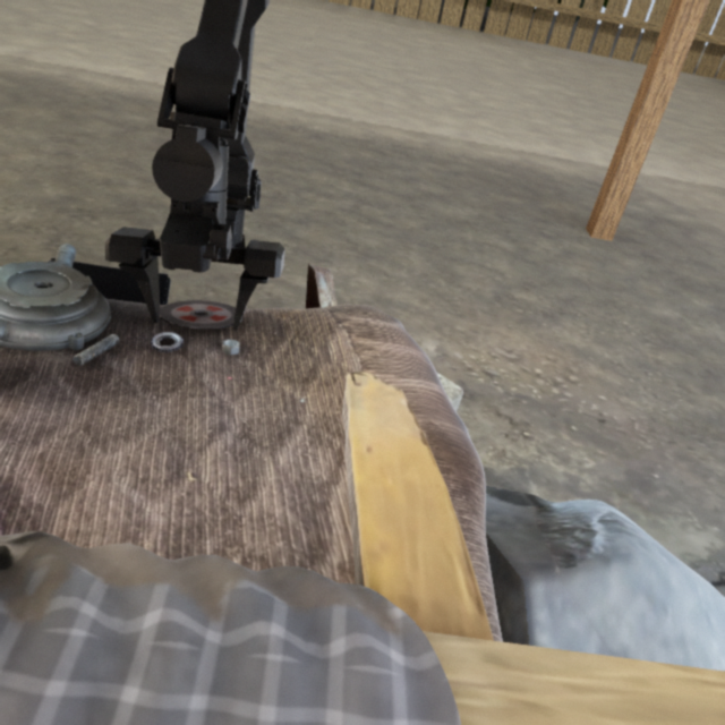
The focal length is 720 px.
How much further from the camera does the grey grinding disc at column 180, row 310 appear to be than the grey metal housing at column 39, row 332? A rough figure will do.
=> It's 12 cm farther away.
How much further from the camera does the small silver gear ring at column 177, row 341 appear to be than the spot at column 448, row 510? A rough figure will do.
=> It's 28 cm farther away.
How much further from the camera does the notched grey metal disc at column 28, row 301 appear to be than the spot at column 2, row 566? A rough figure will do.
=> It's 39 cm farther away.
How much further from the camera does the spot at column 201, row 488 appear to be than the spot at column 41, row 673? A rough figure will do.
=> It's 30 cm farther away.
